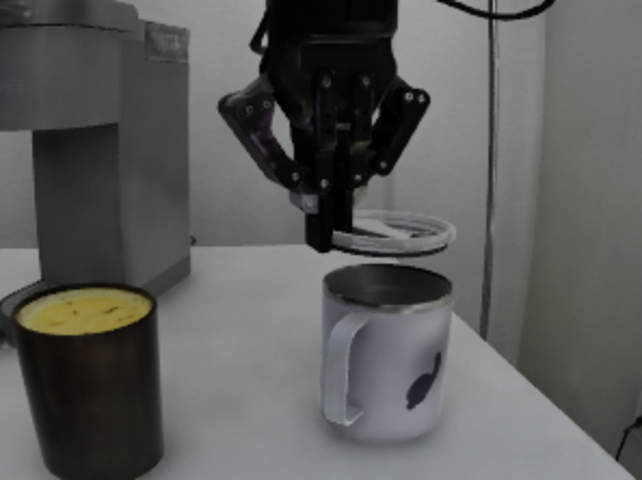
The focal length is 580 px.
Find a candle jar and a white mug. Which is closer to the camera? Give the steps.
Candle jar: at (70, 377), depth ≈ 27.9 cm
White mug: at (372, 312), depth ≈ 34.1 cm
Depths: 27.9 < 34.1
Answer: candle jar
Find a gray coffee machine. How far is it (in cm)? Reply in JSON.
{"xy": [63, 87], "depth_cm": 43.3}
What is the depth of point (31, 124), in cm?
42.3
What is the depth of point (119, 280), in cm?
53.8
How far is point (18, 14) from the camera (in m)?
0.399
